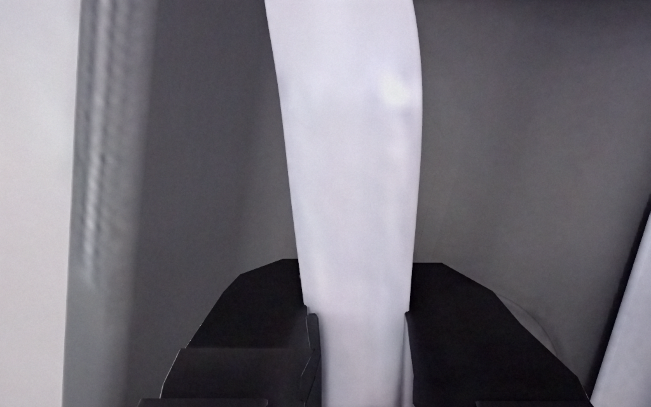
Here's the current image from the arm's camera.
Q1. Which one's nearer, the surface at [449, 299] or the surface at [40, 125]?
A. the surface at [40, 125]
B. the surface at [449, 299]
A1. B

Q2. Range to the surface at [327, 147]?
A. 2.2 cm
B. 8.2 cm
C. 4.2 cm
A2. B

Q3. Range to the surface at [417, 315]?
A. 15.0 cm
B. 9.0 cm
A3. B

